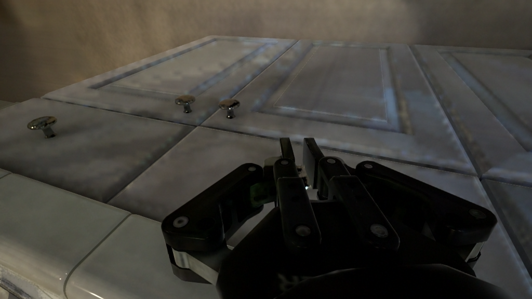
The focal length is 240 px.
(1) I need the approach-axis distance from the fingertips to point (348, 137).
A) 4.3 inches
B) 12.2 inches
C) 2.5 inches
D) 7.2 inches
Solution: A) 4.3 inches
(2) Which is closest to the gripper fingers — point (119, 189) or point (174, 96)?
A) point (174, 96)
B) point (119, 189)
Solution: B) point (119, 189)
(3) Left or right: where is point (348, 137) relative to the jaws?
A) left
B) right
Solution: B) right
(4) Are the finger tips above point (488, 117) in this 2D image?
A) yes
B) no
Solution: B) no
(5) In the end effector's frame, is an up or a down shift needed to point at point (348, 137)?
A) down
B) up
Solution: A) down
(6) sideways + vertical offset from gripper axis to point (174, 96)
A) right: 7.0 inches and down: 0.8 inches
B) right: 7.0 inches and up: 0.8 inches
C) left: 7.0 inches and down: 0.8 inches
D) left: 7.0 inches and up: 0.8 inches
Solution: C) left: 7.0 inches and down: 0.8 inches
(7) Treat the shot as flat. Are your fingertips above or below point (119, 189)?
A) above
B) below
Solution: A) above
